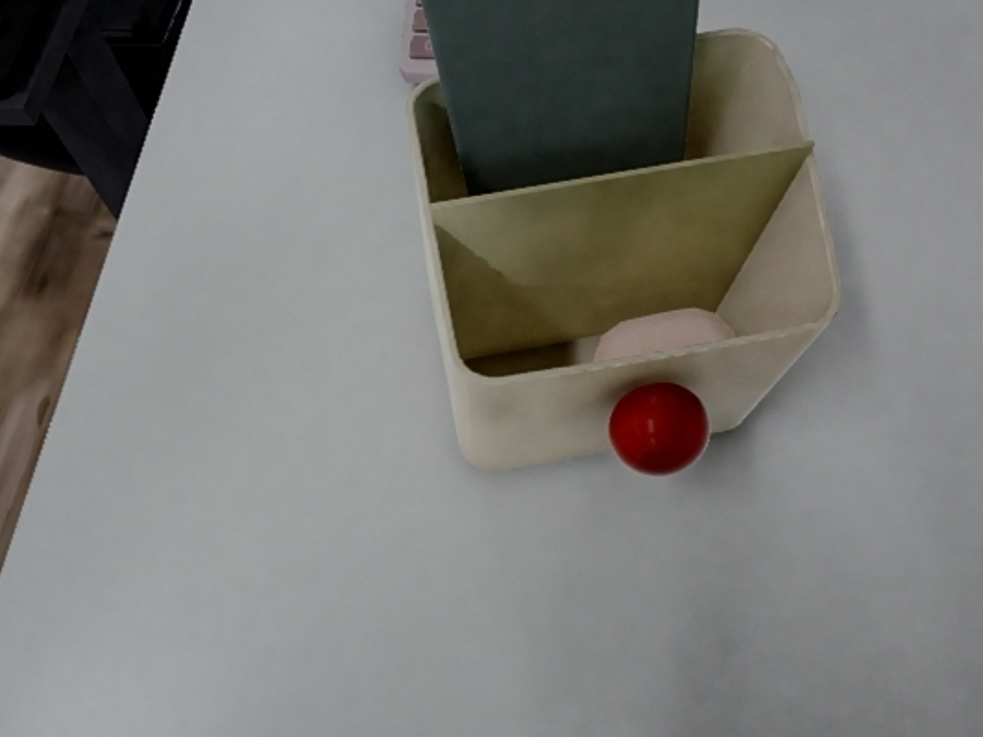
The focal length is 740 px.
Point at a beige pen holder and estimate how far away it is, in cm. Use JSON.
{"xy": [547, 279], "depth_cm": 26.9}
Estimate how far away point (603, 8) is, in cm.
21.9
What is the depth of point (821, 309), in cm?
23.4
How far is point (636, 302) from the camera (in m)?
0.294
